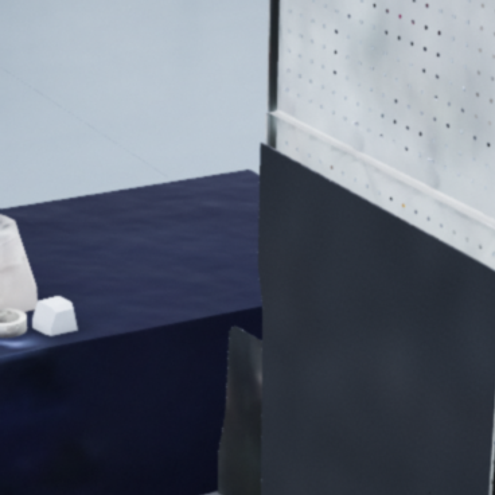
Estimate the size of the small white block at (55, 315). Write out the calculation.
True span ≈ 7.9 cm
Opposite edges: (32, 320), (73, 312)
Span in the image = √((73 − 32)² + (320 − 312)²) = 42 px
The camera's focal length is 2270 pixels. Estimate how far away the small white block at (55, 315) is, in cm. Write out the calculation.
Distance from the camera = focal length × true span / span in the image = 2270 × 7.9 / 42 = 427.0 cm
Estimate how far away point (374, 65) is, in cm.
306.0
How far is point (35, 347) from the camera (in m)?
4.090
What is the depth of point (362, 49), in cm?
307.5
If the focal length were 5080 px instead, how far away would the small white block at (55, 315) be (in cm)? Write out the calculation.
Distance from the camera = focal length × true span / span in the image = 5080 × 7.9 / 42 = 955.5 cm
